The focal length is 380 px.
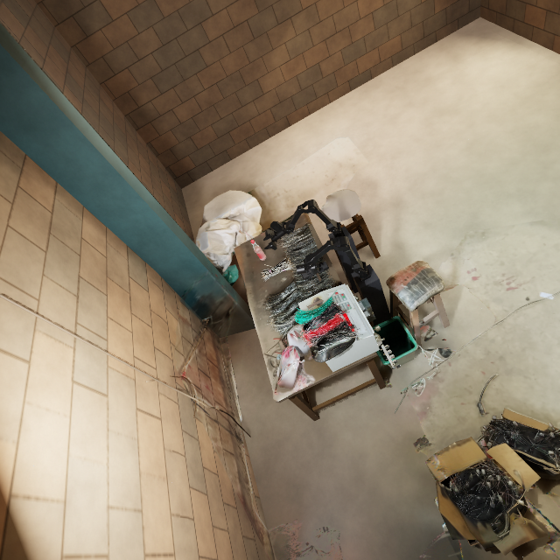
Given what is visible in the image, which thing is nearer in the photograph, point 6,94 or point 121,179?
point 6,94

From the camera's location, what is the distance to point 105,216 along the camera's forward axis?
229.2cm

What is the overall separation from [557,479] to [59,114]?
10.573 feet

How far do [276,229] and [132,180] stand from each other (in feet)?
3.25

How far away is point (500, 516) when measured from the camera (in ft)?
6.63

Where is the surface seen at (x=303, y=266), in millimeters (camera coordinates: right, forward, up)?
(148, 2427, 86)

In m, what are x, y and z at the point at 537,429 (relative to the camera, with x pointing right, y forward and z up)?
(1.497, 2.213, -0.867)

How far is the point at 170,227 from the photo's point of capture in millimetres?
2421

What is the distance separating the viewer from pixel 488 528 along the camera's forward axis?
201.4cm

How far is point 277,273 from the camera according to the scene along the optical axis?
2.83 metres

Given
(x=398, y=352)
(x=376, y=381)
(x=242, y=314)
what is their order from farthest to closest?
(x=242, y=314) > (x=398, y=352) > (x=376, y=381)

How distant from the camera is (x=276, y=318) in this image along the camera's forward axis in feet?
8.50

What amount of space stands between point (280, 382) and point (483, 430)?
1.32m

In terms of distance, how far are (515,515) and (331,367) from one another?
1.23 m

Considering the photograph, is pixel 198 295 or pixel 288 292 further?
pixel 198 295

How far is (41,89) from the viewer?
167.9 cm

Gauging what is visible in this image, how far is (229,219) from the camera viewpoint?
3.58 metres

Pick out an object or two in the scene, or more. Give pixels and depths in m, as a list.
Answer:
- tape wrapped stool (418,284): 2.481 m
- white machine (343,292): 2.265 m
